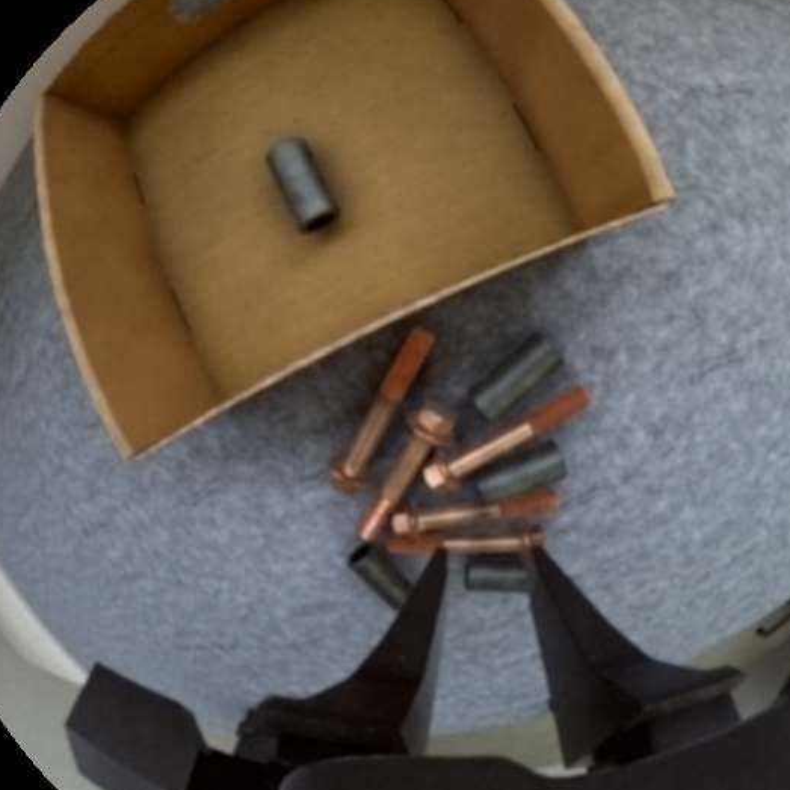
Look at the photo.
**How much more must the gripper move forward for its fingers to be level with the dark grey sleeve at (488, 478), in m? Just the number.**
0.035

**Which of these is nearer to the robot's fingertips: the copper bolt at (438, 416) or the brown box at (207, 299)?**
copper bolt

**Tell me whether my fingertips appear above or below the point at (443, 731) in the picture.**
above

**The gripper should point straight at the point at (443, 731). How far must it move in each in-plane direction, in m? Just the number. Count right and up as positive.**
-0.019, -0.276

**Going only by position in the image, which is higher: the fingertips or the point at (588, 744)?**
the fingertips

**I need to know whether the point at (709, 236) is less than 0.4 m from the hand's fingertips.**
yes

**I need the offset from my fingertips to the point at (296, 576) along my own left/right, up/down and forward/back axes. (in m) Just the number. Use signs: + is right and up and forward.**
-0.101, -0.069, 0.041

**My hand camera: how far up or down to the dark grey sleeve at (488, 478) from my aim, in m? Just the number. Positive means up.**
0.008

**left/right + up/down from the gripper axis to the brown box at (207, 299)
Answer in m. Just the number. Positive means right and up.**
-0.120, 0.082

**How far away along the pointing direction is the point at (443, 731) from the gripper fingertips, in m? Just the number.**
0.015

